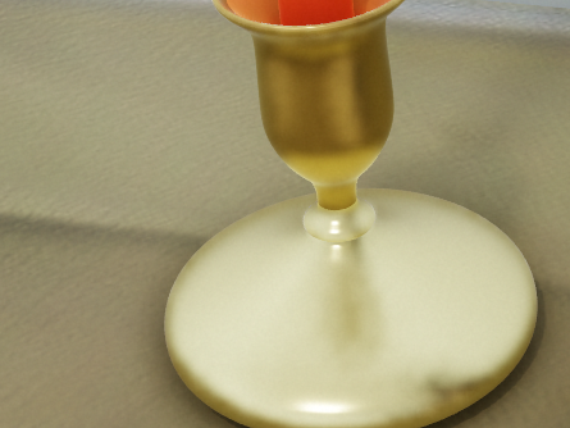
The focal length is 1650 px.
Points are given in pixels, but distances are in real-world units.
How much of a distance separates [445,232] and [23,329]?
0.283 feet

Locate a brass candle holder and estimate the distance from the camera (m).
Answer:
[290,277], 0.300 m

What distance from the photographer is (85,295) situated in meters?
0.34

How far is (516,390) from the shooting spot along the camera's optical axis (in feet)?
0.98

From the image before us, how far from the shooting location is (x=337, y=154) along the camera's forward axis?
280 mm

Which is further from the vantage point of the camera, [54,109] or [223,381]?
[54,109]

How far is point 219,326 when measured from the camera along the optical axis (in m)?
0.30

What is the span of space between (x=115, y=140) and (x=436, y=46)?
8.2cm

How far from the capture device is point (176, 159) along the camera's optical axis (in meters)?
0.37

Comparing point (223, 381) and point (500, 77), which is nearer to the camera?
point (223, 381)

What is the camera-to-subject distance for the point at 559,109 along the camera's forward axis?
0.37 meters

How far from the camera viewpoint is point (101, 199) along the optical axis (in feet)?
1.19

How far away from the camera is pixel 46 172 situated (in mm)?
374

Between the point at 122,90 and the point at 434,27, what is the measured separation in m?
0.08

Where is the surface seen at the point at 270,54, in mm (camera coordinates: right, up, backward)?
(-2, 26, -273)

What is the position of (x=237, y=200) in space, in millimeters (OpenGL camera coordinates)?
(-10, 3, -357)

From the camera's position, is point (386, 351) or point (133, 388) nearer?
point (386, 351)
